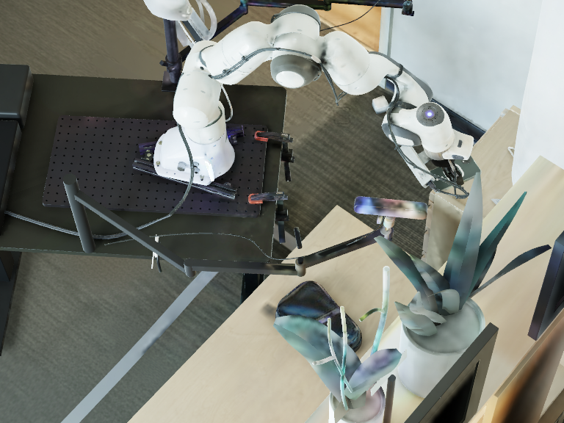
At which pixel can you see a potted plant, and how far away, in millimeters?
(311, 338), 2230 millimeters

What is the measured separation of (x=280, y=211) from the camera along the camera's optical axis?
3732 mm

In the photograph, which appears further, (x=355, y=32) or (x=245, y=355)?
(x=355, y=32)

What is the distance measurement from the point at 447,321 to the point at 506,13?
6.297ft

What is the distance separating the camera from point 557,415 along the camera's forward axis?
10.951 ft

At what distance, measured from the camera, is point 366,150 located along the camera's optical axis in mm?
4720

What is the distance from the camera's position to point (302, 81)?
3195mm

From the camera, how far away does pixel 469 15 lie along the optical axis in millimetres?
4255

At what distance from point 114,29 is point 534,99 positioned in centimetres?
221.9

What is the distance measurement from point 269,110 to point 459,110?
1044 millimetres

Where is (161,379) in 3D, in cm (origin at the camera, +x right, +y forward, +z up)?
(-38.7, 426.2, -53.8)

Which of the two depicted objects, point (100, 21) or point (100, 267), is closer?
point (100, 267)

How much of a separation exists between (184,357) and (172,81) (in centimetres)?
93.7

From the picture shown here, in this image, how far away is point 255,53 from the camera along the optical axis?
320.8cm

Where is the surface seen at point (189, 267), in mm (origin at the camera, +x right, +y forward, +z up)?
(-224, 3225, -136)

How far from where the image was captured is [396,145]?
337.4 centimetres

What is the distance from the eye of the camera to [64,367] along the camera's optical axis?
168.97 inches

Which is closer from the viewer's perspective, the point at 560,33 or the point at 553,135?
the point at 560,33
